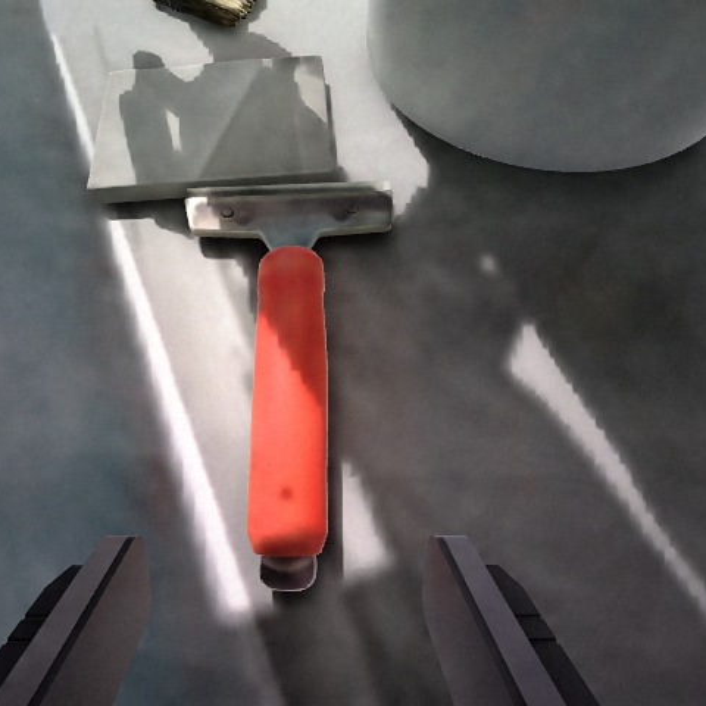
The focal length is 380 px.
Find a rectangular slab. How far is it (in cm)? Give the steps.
Position in the image: (250, 121)
Edge pixels: (95, 139), (327, 119)
Apparent span = √((327 - 95)² + (139 - 119)²) = 233 px
Physical span ≈ 12.7 cm
Distance from the camera = focal length · physical span / apparent span = 380 · 12.7 / 233 = 20.7 cm
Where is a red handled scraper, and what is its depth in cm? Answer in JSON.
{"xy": [268, 215], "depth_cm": 18.7}
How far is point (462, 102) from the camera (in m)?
0.187
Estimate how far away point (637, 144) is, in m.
0.183
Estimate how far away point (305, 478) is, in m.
0.135
